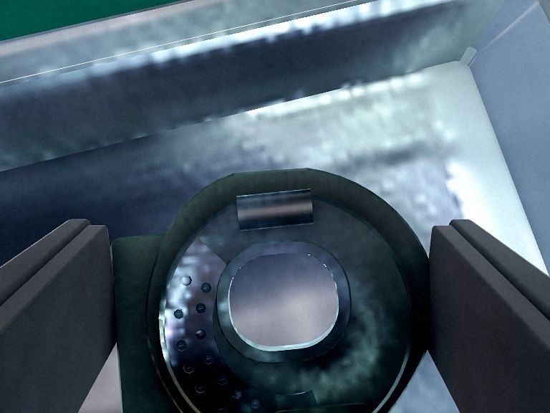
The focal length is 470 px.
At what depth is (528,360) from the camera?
5.0cm

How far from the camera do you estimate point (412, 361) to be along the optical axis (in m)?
0.08

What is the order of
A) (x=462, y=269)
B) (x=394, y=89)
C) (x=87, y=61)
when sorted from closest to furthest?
(x=462, y=269)
(x=87, y=61)
(x=394, y=89)

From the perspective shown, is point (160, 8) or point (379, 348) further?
point (160, 8)

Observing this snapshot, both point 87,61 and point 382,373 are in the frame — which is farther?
point 87,61

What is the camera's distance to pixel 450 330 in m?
0.07

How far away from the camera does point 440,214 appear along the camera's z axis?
132 mm

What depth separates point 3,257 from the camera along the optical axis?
0.421ft

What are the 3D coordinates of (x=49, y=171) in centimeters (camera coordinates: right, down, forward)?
(-6.4, -1.0, 13.3)

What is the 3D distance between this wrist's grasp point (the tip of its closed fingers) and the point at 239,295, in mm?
45

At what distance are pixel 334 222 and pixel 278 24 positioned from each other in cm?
6.8

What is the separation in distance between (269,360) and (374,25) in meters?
0.10

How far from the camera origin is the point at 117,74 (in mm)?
122

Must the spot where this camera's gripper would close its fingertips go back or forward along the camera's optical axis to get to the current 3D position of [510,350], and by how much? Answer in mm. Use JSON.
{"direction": "back", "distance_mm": 30}

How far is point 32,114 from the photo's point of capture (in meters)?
0.12

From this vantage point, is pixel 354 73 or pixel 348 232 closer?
pixel 348 232

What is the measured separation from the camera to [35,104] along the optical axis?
12.2 centimetres

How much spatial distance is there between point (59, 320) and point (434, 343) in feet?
0.19

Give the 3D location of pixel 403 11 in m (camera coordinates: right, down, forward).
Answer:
(0.035, -0.053, 0.128)

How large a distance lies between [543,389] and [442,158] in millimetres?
97

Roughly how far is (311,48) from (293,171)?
0.06 meters

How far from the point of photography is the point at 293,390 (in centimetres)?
7.5

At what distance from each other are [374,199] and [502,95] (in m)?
0.08

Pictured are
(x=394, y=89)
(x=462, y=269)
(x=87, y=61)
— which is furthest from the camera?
(x=394, y=89)

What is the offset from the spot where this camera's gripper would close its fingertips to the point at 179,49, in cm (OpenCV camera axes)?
(-2.4, -5.4, 3.7)

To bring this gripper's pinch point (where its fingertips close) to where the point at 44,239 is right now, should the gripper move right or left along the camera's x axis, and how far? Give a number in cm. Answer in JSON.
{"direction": "left", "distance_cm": 3.5}

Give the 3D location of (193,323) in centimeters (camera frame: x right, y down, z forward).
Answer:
(-1.3, 1.9, 7.5)
